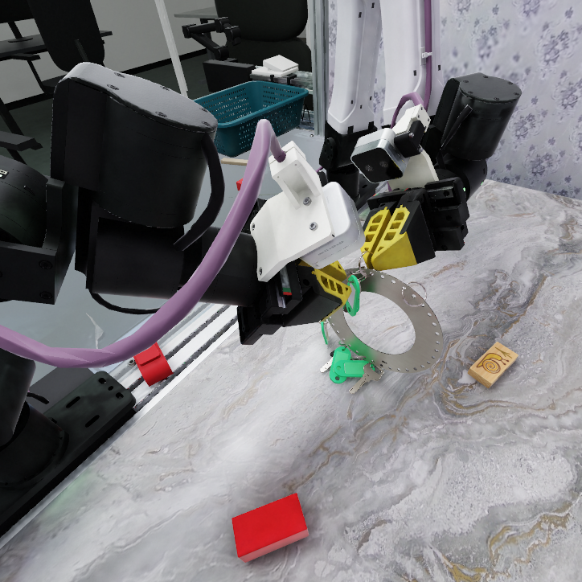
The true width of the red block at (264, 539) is 1.5 inches.
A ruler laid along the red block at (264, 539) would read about 2.3 inches.
